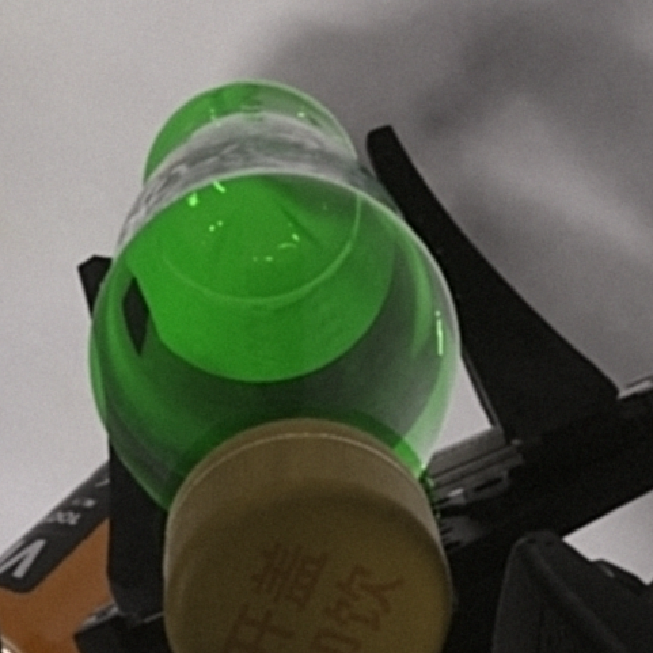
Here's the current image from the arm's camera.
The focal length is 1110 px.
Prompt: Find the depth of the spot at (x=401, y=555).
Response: From the viewpoint of this photo, the spot at (x=401, y=555) is 0.113 meters away.

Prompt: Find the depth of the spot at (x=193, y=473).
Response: From the viewpoint of this photo, the spot at (x=193, y=473) is 0.124 meters away.

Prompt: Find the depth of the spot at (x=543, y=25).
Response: From the viewpoint of this photo, the spot at (x=543, y=25) is 0.318 meters away.

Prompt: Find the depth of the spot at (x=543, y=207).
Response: From the viewpoint of this photo, the spot at (x=543, y=207) is 0.341 meters away.

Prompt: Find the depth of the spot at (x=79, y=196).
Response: From the viewpoint of this photo, the spot at (x=79, y=196) is 0.415 meters away.

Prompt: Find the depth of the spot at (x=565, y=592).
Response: From the viewpoint of this photo, the spot at (x=565, y=592) is 0.100 meters away.

